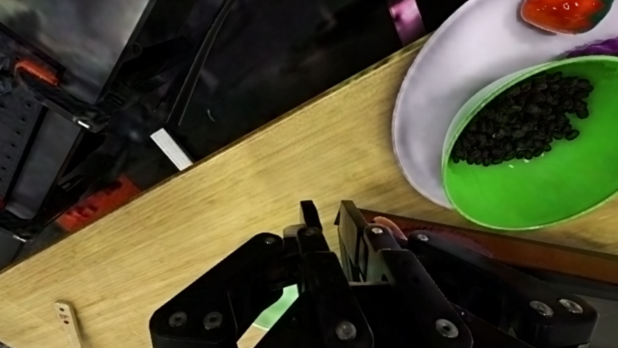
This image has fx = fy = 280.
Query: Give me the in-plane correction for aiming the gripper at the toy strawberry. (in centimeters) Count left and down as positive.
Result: (-19.2, -13.4)
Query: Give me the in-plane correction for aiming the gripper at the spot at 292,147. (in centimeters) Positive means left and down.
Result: (1.1, -0.8)
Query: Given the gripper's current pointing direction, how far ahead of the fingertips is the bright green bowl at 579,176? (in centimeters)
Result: 7.9
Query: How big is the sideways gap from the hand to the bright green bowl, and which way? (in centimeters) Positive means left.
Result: -25.5
